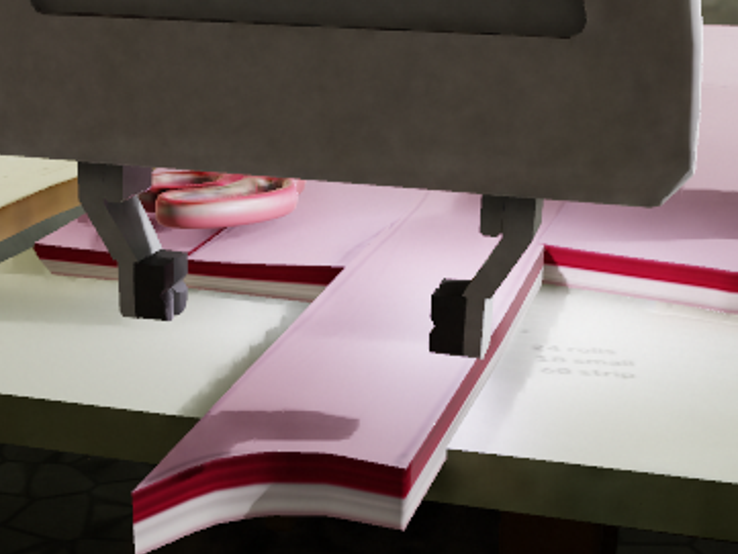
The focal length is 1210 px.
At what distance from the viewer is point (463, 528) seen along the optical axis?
7.389 feet

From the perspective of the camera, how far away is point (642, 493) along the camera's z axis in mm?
352

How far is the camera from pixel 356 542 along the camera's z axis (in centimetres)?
218.6

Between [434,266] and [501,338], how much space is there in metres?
0.07

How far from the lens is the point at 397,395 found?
1.187ft

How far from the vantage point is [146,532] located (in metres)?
0.30

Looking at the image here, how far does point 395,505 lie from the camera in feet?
1.04

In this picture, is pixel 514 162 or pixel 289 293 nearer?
pixel 514 162

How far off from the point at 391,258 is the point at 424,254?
16mm

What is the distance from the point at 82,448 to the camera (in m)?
0.39

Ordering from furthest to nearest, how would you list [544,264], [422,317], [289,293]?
1. [544,264]
2. [289,293]
3. [422,317]

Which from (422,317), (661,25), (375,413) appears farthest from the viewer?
(422,317)

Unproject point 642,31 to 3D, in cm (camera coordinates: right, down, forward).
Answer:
(6.2, -5.5, 28.4)

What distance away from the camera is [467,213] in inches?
23.28

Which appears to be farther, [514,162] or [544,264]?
[544,264]

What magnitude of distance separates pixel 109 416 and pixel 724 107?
0.73 meters

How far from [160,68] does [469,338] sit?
108 millimetres

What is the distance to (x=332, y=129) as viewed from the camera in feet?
1.01

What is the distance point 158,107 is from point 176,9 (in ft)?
0.08

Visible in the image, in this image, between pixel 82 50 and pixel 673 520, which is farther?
pixel 673 520

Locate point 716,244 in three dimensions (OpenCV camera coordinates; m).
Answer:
(0.152, -0.014, 0.545)

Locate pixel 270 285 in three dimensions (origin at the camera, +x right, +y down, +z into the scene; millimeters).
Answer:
(-41, 3, 508)

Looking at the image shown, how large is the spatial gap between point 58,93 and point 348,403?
12.0 centimetres
